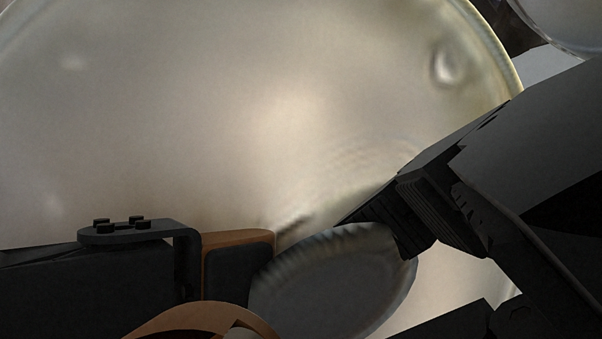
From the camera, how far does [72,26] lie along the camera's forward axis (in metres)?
0.113

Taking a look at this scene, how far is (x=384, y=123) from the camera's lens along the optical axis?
0.418 feet

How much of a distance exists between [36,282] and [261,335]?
6.9 centimetres

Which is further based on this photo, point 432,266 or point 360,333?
point 432,266

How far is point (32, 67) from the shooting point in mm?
112

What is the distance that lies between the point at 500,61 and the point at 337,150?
110 mm

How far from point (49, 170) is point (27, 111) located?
2.3cm

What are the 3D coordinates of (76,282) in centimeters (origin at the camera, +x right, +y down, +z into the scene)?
(-4.8, 2.4, 6.6)

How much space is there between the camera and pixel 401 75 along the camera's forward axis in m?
0.132

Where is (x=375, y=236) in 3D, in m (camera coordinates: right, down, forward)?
(0.023, 0.021, 0.095)

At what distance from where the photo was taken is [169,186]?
0.364 ft

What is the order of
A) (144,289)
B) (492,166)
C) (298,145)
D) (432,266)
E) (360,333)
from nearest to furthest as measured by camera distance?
(492,166) < (144,289) < (360,333) < (298,145) < (432,266)

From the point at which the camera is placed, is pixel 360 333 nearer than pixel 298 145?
Yes

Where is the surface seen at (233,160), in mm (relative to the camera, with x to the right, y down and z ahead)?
(-25, -3, 113)

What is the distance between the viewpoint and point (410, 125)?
0.132 meters

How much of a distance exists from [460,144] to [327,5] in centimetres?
9.9

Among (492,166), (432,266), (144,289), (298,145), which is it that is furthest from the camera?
(432,266)

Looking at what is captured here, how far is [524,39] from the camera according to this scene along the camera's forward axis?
491 millimetres

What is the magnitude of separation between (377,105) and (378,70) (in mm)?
15

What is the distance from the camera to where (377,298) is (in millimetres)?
95

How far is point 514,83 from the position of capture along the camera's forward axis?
16.3 cm

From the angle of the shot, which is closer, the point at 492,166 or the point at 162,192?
the point at 492,166
